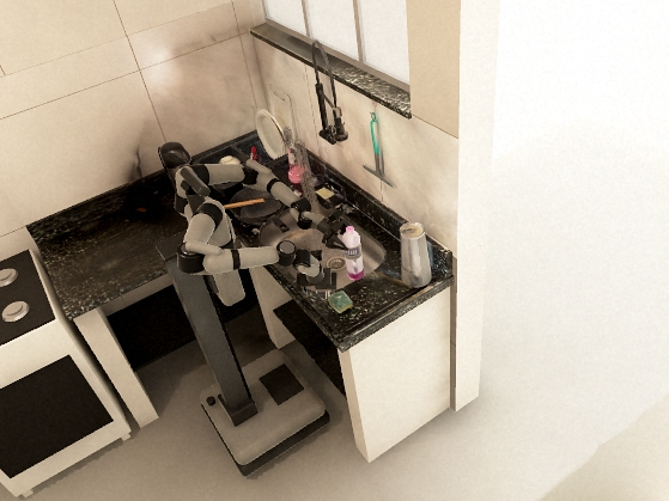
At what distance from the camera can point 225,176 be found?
7.338 ft

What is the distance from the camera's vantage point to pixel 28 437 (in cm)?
256.3

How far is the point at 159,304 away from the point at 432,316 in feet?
5.34

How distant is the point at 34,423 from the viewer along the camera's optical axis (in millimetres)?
2546

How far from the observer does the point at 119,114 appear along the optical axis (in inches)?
106.08

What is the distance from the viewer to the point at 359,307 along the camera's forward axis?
2.18 metres

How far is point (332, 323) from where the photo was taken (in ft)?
7.03

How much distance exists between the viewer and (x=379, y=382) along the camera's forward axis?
237.5 centimetres

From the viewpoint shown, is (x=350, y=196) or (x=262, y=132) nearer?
(x=350, y=196)

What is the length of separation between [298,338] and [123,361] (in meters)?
0.83

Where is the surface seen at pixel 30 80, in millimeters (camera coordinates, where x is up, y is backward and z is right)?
(705, -2426, -1261)

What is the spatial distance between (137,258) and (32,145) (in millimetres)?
667

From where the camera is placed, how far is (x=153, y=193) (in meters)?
2.96

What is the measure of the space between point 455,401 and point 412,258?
3.165ft

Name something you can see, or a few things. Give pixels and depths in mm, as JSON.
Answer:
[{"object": "dish soap bottle", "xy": [356, 260], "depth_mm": 2173}, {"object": "stainless steel canister", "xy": [418, 248], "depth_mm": 2118}]

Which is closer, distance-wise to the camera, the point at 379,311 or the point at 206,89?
the point at 379,311

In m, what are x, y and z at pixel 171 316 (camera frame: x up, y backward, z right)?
(-0.356, -3.145, -0.880)

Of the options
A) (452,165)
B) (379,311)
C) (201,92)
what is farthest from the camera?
(201,92)
